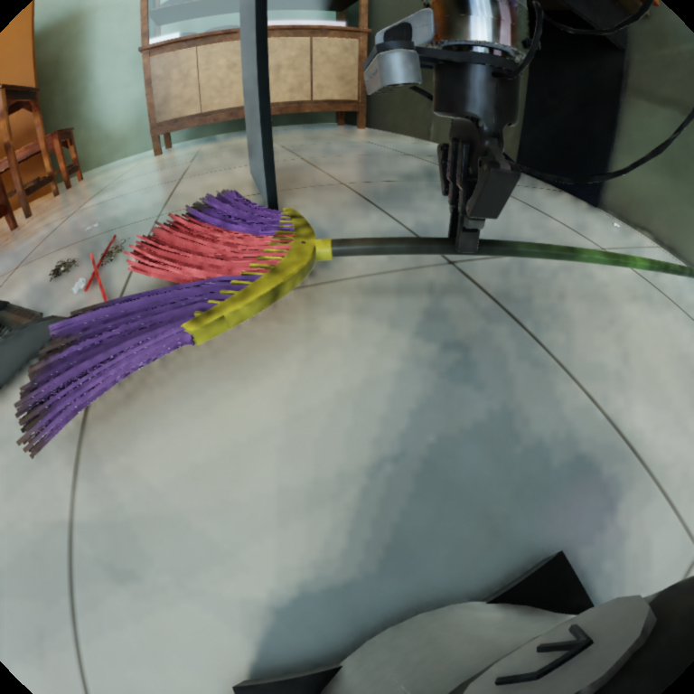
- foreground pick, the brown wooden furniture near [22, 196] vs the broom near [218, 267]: The broom
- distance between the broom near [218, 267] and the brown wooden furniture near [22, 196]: 165.3 centimeters
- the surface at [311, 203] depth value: 53.9 centimeters
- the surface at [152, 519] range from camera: 14.8 centimeters
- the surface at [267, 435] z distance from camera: 19.8 centimeters
